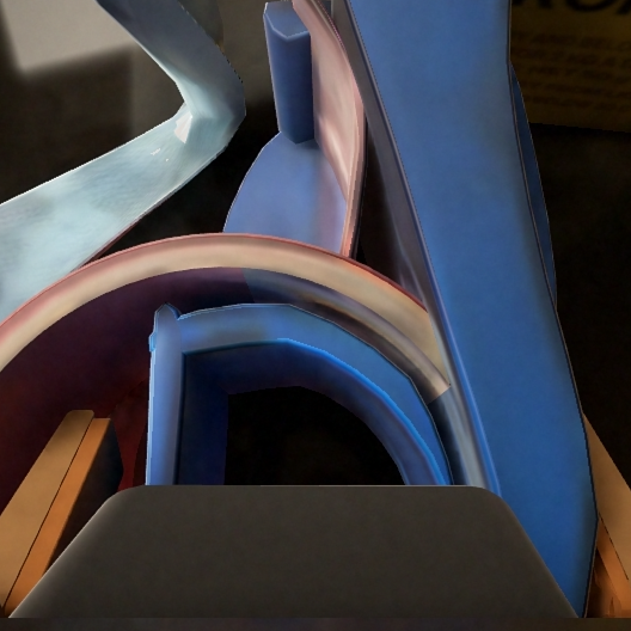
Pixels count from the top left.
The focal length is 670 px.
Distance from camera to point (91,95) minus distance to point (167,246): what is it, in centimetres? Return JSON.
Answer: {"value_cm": 11.8}
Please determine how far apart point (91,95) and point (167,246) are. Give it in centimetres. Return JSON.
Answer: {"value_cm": 14.2}
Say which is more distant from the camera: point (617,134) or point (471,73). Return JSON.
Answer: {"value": "point (617,134)"}
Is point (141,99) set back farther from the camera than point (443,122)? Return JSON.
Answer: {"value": true}
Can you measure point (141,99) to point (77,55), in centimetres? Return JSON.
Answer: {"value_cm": 2.7}
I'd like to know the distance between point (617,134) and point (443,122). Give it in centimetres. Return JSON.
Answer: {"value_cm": 14.2}
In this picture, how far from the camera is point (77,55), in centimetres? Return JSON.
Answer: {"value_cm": 22.1}
